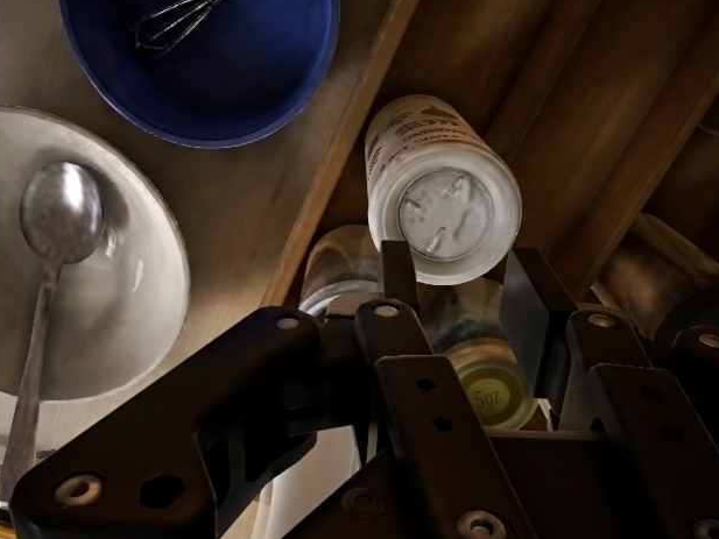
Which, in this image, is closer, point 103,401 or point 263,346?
point 263,346

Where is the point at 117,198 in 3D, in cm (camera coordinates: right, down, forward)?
(-11.9, -3.5, 31.4)

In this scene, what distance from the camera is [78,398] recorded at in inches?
12.19

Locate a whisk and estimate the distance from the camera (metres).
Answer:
(180,38), 0.273 metres

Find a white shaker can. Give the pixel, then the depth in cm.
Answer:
(472, 231), 20.9 cm

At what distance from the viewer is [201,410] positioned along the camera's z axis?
0.295ft

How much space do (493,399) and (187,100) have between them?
7.69 inches

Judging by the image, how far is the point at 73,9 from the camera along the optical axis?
0.818ft

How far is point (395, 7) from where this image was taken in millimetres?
244

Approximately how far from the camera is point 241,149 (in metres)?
0.316

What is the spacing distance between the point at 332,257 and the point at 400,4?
107 millimetres

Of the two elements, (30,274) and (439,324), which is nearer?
(439,324)

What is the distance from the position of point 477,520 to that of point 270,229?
276mm

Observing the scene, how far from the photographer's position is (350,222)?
1.052 feet

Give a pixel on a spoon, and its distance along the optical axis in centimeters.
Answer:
(51, 197), 31.0 centimeters

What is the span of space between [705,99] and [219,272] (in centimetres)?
24.2

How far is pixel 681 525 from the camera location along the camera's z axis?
6.9 cm

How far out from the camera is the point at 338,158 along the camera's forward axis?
266mm

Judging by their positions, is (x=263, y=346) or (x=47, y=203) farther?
(x=47, y=203)

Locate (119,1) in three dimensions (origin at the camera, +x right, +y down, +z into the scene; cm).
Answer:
(-10.6, -11.9, 28.3)
